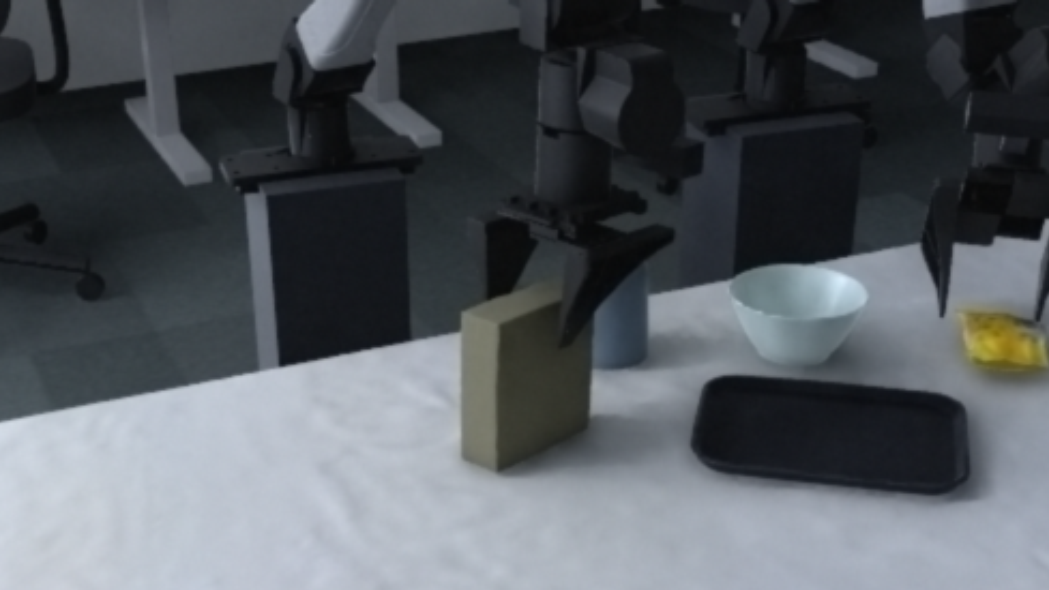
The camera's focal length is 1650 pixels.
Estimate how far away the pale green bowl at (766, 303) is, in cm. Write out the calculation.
Physical size ~ 9.9 cm
Opposite edges: (738, 315), (859, 315)
Size in pixels = 859 - 738 = 121 px
Distance from the camera = focal length * physical size / size in pixels = 1650 * 9.9 / 121 = 135.0 cm
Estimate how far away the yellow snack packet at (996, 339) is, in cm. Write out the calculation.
Physical size ~ 7.1 cm
Opposite edges: (963, 335), (1046, 347)
Size in pixels = sqrt((1046 - 963)**2 + (347 - 335)**2) = 84 px
Distance from the camera = focal length * physical size / size in pixels = 1650 * 7.1 / 84 = 139.5 cm
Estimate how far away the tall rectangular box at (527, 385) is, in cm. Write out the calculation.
Physical size ~ 13.3 cm
Opposite edges: (527, 287), (527, 458)
Size in pixels = 458 - 287 = 171 px
Distance from the camera = focal length * physical size / size in pixels = 1650 * 13.3 / 171 = 128.3 cm
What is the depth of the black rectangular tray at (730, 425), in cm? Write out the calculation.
Physical size ~ 20.7 cm
Opposite edges: (695, 420), (969, 447)
Size in pixels = sqrt((969 - 695)**2 + (447 - 420)**2) = 275 px
Distance from the camera = focal length * physical size / size in pixels = 1650 * 20.7 / 275 = 124.2 cm
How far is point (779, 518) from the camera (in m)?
1.196
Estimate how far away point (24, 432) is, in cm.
135.5
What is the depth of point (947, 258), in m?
1.419
